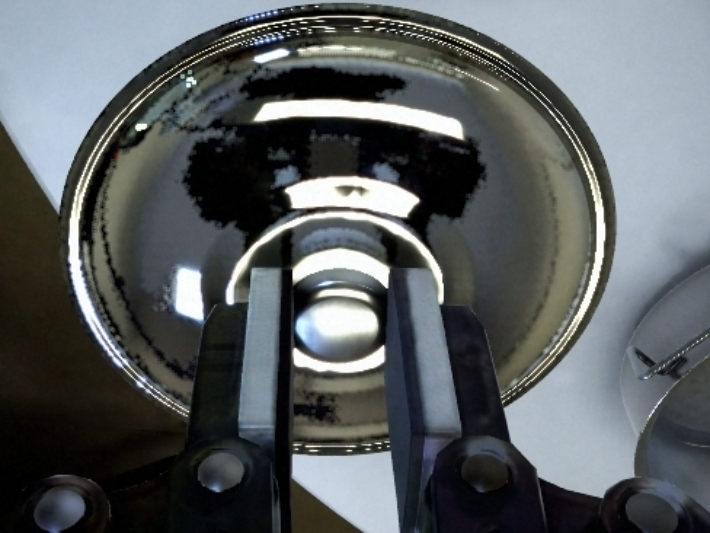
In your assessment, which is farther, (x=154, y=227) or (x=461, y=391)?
(x=154, y=227)

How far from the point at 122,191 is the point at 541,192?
66 millimetres

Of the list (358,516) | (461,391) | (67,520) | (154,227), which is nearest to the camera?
(67,520)

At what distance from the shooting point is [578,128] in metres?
0.145

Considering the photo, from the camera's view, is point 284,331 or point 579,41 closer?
point 284,331

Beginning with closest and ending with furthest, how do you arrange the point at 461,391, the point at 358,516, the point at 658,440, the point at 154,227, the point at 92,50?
the point at 461,391
the point at 154,227
the point at 92,50
the point at 658,440
the point at 358,516

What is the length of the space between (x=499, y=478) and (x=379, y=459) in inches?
8.61

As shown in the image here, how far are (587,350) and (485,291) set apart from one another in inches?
5.97

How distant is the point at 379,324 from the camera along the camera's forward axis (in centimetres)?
14.8

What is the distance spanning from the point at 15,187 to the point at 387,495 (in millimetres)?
880

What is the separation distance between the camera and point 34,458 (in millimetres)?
1366

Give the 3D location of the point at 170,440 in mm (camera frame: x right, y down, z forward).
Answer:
(-272, 257, 1360)

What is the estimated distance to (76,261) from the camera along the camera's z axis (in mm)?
156

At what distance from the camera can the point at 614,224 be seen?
0.515 feet

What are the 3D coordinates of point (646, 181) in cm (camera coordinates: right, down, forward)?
(8.0, -2.3, 26.0)

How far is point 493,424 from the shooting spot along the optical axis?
0.122m

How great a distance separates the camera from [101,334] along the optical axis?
0.545 ft

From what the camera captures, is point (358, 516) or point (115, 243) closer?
point (115, 243)

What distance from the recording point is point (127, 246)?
0.490ft

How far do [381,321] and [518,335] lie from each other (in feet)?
0.097

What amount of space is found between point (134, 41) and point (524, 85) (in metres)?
0.121

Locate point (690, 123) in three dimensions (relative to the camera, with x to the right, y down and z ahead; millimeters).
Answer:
(88, -38, 250)

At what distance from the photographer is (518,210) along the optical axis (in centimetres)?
14.8
